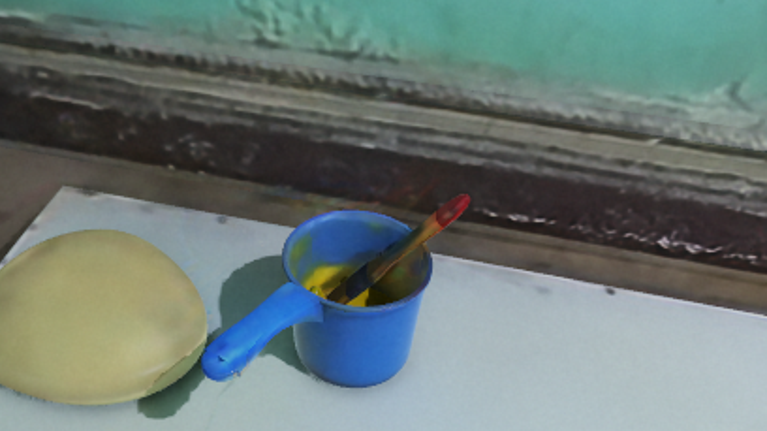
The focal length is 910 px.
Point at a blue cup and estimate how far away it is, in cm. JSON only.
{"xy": [367, 324], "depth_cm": 84.1}
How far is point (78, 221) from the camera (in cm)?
112.5
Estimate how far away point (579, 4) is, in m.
0.880
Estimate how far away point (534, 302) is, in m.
1.003
